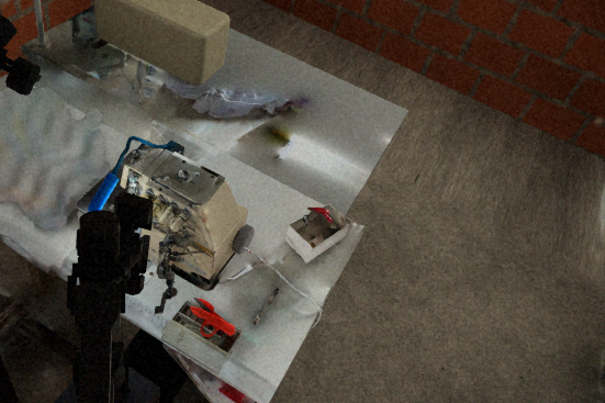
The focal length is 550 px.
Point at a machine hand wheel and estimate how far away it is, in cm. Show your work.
Pixel: (245, 239)
Edges: (236, 252), (249, 226)
Apparent size = √((249 − 236)² + (252 − 226)²) = 29 px
True size ≈ 6.3 cm
Depth = focal length × true size / apparent size = 550 × 6.3 / 29 = 119.5 cm
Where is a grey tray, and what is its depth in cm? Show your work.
Pixel: (189, 335)
Edges: (172, 319), (229, 352)
Apparent size = √((229 − 172)² + (352 − 319)²) = 66 px
True size ≈ 13.4 cm
Depth = focal length × true size / apparent size = 550 × 13.4 / 66 = 111.7 cm
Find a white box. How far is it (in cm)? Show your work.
Pixel: (324, 234)
Edges: (295, 251), (338, 211)
Apparent size = √((338 − 295)² + (251 − 211)²) = 59 px
True size ≈ 14.5 cm
Depth = focal length × true size / apparent size = 550 × 14.5 / 59 = 135.2 cm
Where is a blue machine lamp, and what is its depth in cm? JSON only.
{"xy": [104, 197], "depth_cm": 102.3}
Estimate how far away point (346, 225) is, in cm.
127.9
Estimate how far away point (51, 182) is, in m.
1.271
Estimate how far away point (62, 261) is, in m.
1.170
